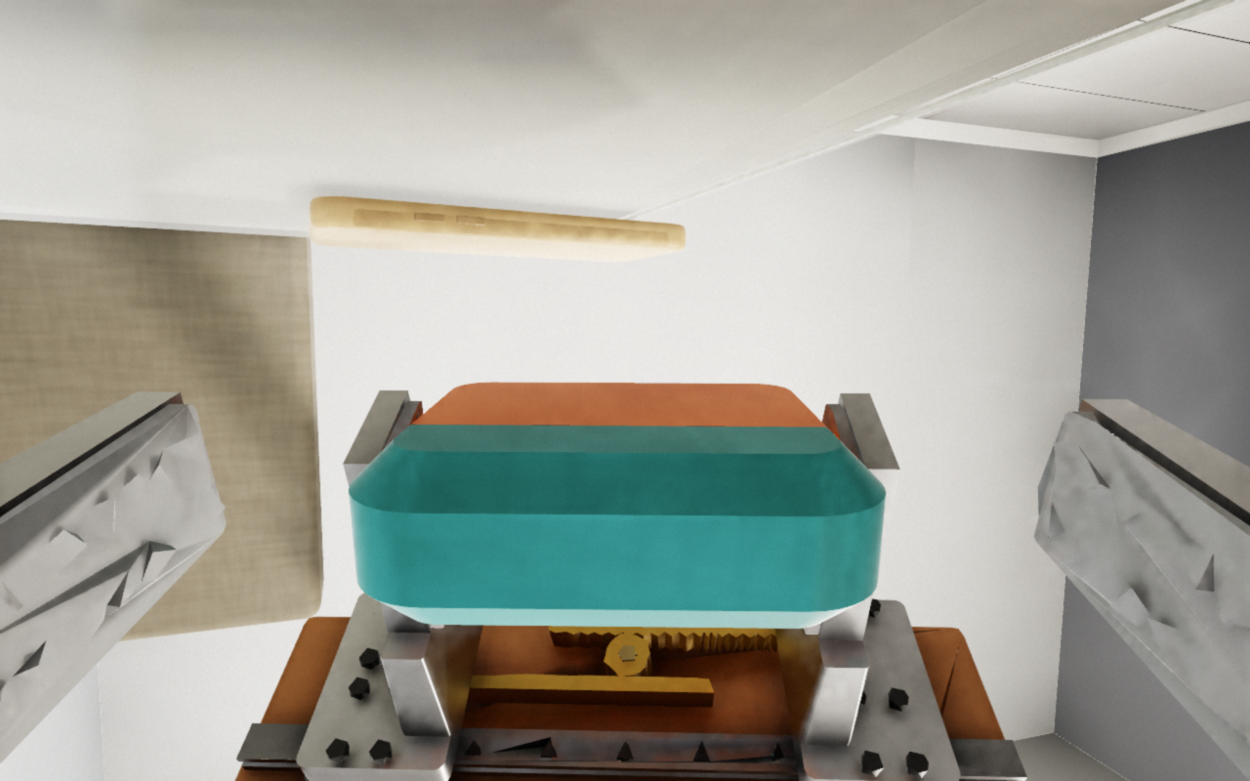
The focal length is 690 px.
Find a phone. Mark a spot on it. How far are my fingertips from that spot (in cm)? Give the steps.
Where the fingertips would meet: at (625, 470), depth ≈ 7.1 cm
Phone: at (366, 223), depth ≈ 24.4 cm
Ahead = object depth − fingertip depth = 24.4 − 7.1 = 17.3 cm
Right of the fingertips ≈ -9.1 cm
Down from the fingertips ≈ -6.7 cm
Total distance = √(ahead² + right² + down²) = √(17.3² + (-9.1)² + (-6.7)²) = 20.7 cm
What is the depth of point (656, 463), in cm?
7.2
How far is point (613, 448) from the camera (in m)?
0.075
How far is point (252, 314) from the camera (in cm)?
37.8
